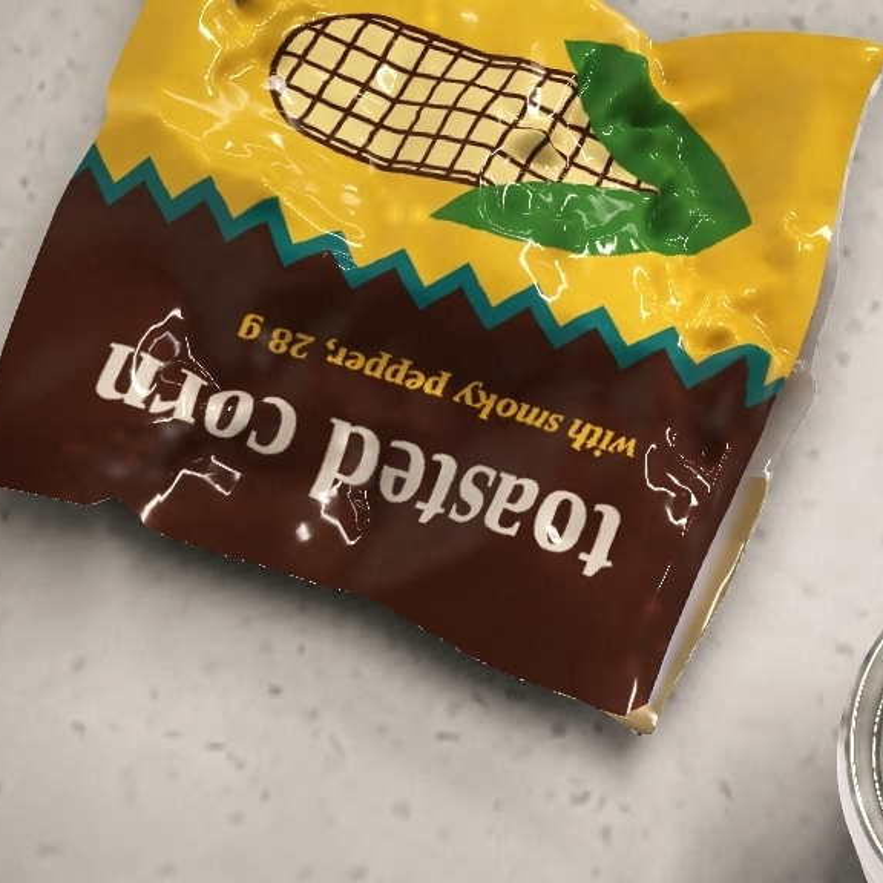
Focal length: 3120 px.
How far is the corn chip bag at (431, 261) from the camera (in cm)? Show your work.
True size ≈ 13.0 cm
Edge pixels: (98, 134), (810, 407)
Size in the image = √((810 - 98)² + (407 - 134)²) = 763 px
Distance = focal length · true size / size in the image = 3120 · 13.0 / 763 = 53.2 cm
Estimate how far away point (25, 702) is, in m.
0.535
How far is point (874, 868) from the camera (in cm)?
42.2
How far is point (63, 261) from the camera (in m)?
0.531
